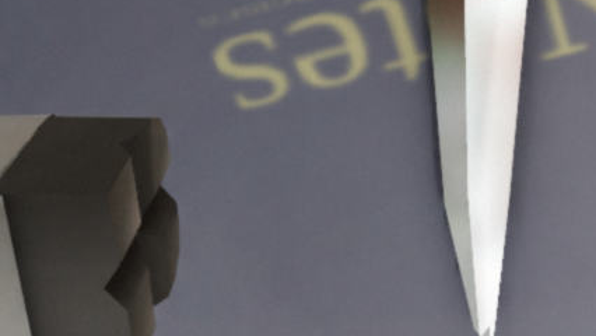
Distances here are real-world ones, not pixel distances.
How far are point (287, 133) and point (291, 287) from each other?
3.6 centimetres

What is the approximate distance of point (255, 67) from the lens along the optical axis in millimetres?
214

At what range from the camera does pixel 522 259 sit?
0.738ft

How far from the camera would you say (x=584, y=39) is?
0.659 feet

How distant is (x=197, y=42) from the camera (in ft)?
0.698

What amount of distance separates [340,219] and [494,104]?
1.68 inches

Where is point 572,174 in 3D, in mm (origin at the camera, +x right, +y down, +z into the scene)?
(55, 1, 214)

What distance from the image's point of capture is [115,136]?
0.097 meters

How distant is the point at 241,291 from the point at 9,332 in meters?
0.146

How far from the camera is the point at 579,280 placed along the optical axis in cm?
22.5

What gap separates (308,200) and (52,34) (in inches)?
2.33

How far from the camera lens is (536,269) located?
0.740ft

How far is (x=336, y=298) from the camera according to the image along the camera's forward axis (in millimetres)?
236

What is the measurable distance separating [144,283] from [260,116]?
0.122m

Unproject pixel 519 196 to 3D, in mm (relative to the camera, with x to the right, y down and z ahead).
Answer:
(45, 6, 218)

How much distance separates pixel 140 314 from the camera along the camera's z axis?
0.097m

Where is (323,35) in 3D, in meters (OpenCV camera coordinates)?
(0.005, -0.025, 0.208)
